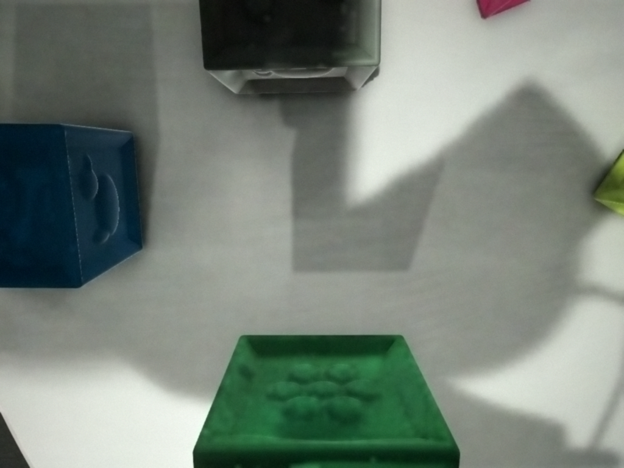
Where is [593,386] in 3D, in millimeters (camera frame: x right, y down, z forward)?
(142, 77, 205)

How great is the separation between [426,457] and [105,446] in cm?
19.6

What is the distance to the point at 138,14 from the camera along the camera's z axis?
16.8 cm

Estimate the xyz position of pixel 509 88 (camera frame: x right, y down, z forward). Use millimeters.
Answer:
(86, -63, 175)

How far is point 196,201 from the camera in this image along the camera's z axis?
0.184 meters

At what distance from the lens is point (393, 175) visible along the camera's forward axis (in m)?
0.182

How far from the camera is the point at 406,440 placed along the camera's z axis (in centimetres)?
8.4

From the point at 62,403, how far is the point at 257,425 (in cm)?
16.6

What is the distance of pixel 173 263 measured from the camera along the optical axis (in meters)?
0.190

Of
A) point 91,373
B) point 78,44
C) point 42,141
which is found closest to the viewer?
point 42,141

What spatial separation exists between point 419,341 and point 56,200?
0.165 meters

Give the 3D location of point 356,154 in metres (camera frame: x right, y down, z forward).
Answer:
(0.020, -0.035, 0.180)

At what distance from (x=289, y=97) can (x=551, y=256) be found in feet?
0.466

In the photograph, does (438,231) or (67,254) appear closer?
(67,254)

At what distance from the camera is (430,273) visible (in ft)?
0.630

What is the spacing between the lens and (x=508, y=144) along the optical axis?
180 mm

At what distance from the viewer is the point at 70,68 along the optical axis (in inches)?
6.77

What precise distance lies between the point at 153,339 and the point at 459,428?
16.2 cm

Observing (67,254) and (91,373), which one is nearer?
(67,254)

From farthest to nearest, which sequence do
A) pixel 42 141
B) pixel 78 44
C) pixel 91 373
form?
1. pixel 91 373
2. pixel 78 44
3. pixel 42 141

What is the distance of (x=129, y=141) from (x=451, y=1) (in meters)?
0.148

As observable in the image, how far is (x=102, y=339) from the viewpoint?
0.198 metres
